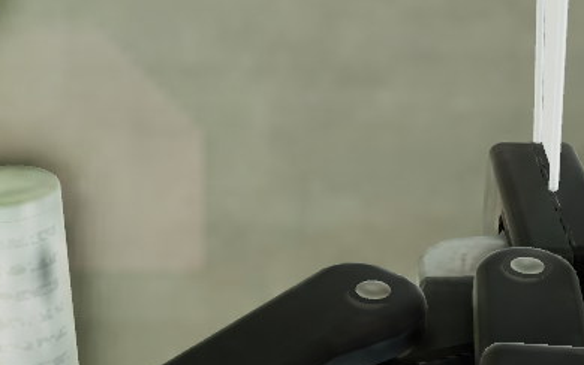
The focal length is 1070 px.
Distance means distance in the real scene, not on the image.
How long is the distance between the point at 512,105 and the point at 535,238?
0.466ft

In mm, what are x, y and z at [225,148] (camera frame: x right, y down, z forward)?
(-17, -9, 280)

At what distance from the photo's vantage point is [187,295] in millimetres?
299

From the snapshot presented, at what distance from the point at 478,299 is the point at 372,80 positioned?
0.517 feet

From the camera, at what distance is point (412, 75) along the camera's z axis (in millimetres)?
269

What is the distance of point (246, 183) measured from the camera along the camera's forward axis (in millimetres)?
284

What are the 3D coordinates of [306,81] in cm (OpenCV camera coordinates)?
(0.4, -2.6, 27.2)

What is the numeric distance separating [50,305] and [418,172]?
0.334 feet

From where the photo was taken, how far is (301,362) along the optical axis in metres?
0.107

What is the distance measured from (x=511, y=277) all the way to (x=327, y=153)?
161 millimetres

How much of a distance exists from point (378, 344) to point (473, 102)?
0.168m

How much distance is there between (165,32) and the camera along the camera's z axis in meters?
0.268

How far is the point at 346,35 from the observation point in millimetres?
266

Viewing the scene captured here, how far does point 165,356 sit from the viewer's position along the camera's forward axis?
308 mm

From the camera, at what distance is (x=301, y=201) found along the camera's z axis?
0.285m

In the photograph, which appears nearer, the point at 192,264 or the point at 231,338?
the point at 231,338

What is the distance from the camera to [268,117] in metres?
0.276

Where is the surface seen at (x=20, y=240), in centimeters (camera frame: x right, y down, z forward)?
(-6.7, 1.4, 26.4)

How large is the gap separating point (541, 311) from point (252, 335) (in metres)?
0.031
